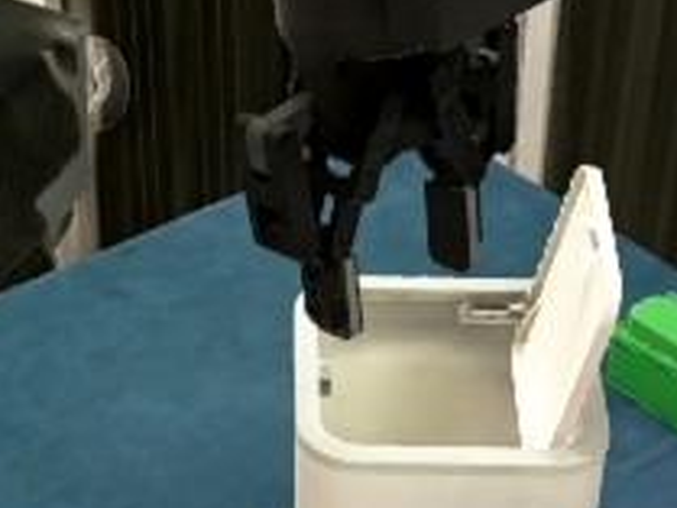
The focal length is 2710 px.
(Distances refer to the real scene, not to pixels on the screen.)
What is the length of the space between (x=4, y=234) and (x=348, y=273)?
36.20 inches

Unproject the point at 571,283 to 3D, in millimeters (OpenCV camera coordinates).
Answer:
(106, 13, 1243)

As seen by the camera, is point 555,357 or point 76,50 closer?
point 555,357

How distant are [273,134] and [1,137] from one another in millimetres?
916

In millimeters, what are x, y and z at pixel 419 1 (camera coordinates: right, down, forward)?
(28, -89, 953)

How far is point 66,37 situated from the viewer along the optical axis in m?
1.96

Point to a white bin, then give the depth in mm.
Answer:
[493, 393], 1341 mm

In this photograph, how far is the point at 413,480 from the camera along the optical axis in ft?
3.93

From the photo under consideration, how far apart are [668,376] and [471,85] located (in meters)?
0.41

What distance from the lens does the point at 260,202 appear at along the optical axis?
3.378 feet

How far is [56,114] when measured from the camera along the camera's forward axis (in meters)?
1.97

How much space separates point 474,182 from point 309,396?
173 mm

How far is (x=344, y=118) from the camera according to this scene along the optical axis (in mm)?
1029

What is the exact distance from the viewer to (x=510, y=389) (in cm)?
134.0

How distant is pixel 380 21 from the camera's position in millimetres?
1003

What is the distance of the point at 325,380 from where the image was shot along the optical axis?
1.25 m
